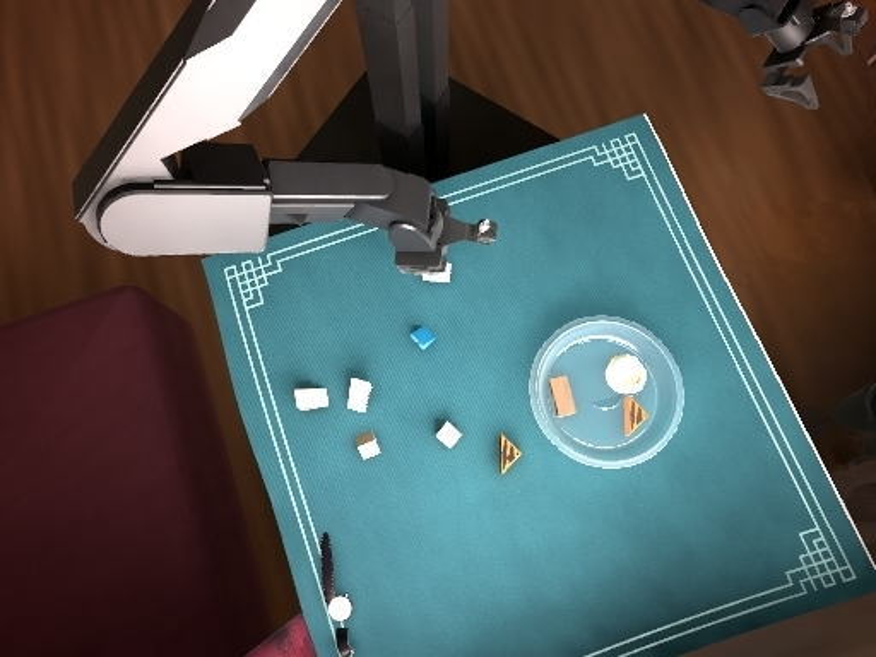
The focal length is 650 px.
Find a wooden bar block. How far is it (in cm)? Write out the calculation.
Position in the image: (563, 402)
Edges: (557, 376), (566, 415)
Apparent size = √((566 − 557)² + (415 − 376)²) = 40 px
Real size ≈ 6.1 cm
Distance = focal length × real size / apparent size = 650 × 6.1 / 40 = 99.1 cm
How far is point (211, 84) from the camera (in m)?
0.595
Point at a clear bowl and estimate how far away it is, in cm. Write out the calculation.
Position in the image: (604, 421)
Edges: (571, 321), (641, 461)
Apparent size = √((641 − 571)² + (461 − 321)²) = 157 px
Real size ≈ 23.1 cm
Distance = focal length × real size / apparent size = 650 × 23.1 / 157 = 95.6 cm
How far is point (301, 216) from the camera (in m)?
0.756
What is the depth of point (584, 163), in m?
1.119
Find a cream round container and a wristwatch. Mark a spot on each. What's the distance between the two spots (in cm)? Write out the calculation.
Cream round container: at (633, 378), depth ≈ 100.9 cm
Wristwatch: at (339, 609), depth ≈ 93.2 cm
Offset across the image ≈ 55.0 cm
Depth offset = 100.9 − 93.2 = 7.7 cm
Total distance = √(offset across the image² + depth offset²) = √(55.0² + 7.7²) = 55.5 cm
